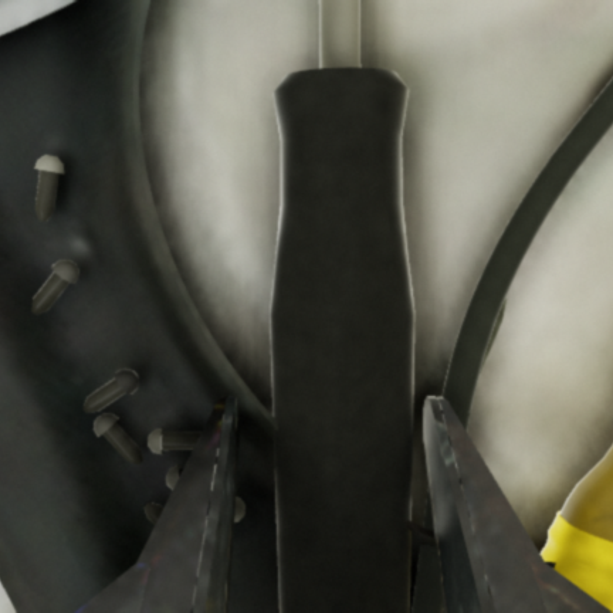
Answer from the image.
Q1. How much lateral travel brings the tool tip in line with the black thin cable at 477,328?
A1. 2.1 cm to the right, more or less.

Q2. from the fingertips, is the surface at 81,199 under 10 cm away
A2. yes

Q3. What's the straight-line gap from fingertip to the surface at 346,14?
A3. 5.1 cm away.

